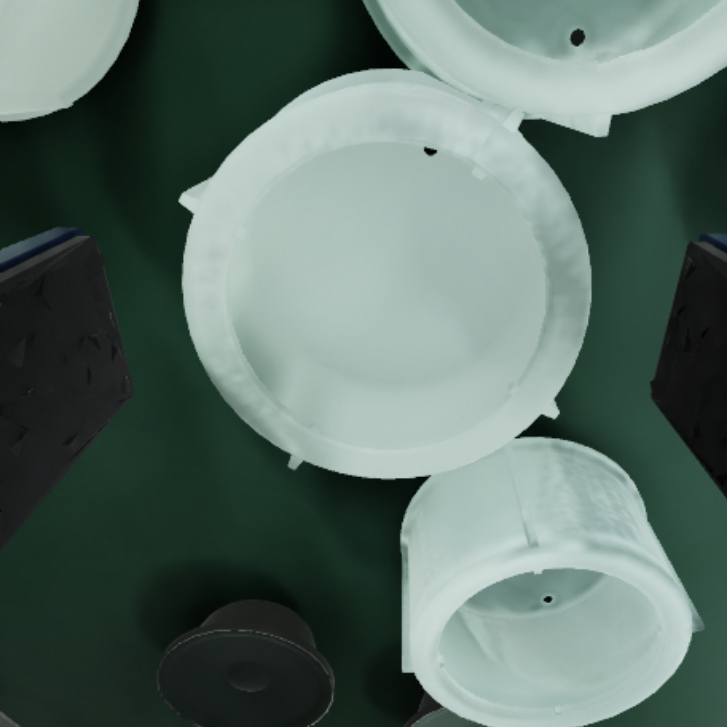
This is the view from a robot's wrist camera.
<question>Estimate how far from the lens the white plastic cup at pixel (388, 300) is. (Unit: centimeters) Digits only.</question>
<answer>12.2</answer>
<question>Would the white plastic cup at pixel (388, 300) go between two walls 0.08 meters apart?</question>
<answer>yes</answer>
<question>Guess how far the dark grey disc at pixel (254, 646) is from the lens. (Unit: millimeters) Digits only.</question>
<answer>164</answer>
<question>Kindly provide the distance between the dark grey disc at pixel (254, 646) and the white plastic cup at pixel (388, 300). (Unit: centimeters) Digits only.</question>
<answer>10.7</answer>
